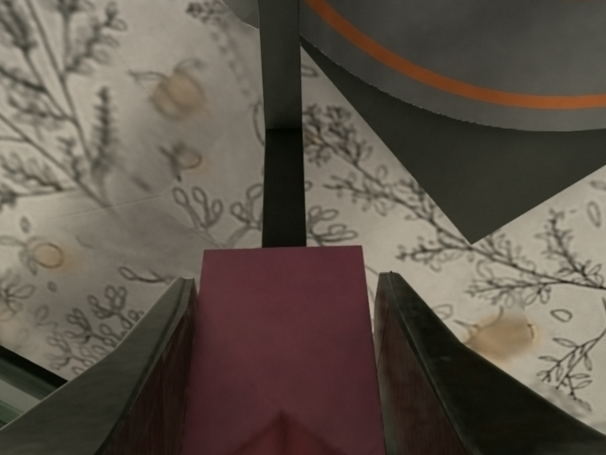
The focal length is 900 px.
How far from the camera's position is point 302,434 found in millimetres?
117

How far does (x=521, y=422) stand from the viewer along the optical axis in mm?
86

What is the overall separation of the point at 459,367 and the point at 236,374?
0.117 feet

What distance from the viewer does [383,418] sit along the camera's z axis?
136mm

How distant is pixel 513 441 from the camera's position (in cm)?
8.1

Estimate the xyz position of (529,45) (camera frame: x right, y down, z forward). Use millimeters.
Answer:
(49, -39, 194)

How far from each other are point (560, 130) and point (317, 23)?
6.2cm

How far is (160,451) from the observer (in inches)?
4.21

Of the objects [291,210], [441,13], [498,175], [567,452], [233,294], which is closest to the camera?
[567,452]

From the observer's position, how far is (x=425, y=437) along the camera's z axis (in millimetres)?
101

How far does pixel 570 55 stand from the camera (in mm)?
195

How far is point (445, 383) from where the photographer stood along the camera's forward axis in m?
0.096

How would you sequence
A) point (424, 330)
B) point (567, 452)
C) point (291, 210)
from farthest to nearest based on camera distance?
point (291, 210)
point (424, 330)
point (567, 452)

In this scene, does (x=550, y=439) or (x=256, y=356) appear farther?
(x=256, y=356)

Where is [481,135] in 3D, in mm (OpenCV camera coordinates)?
(43, -22, 216)

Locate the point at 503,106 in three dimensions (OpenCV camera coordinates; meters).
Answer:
(0.045, -0.027, 0.202)

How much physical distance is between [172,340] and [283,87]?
0.081m

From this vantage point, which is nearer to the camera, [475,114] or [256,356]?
[256,356]

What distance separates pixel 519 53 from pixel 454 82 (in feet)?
0.050

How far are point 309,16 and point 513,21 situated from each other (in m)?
0.043

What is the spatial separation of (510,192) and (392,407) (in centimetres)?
11.1

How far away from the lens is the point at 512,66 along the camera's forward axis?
0.645 feet
